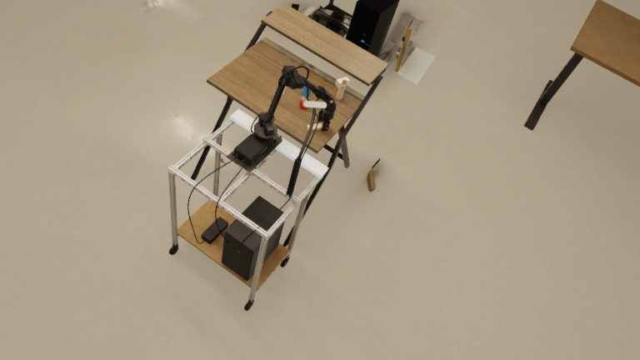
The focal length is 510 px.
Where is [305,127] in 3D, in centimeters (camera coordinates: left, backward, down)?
(6.6, -229.9, -24.1)

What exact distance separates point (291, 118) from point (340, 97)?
286mm

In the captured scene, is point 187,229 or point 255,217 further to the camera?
point 187,229

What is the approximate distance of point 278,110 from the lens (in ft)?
7.63

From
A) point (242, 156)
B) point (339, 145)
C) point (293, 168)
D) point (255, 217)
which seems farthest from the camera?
point (339, 145)

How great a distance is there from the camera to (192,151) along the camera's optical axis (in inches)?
83.96

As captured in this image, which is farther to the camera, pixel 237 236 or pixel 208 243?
pixel 208 243

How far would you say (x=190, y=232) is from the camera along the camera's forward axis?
248.2 centimetres

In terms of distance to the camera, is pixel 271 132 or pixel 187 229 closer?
pixel 271 132

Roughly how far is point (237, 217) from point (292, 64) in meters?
0.93

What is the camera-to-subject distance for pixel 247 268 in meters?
2.29

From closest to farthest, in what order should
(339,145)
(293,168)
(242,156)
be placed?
(293,168) → (242,156) → (339,145)

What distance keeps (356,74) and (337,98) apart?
5.93 inches

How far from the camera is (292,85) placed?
1.93m

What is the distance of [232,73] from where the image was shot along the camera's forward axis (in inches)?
94.79

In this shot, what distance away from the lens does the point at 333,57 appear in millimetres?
2419

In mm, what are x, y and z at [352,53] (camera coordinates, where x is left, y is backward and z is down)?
(-161, -2467, -616)

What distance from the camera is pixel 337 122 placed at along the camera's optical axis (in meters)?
2.36

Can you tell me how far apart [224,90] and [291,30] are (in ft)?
1.51

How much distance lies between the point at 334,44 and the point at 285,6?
350 mm

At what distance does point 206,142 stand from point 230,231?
1.292ft

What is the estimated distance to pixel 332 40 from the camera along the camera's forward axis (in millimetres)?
2497

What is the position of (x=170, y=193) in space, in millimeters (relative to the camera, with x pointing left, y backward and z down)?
(643, -2175, 59)
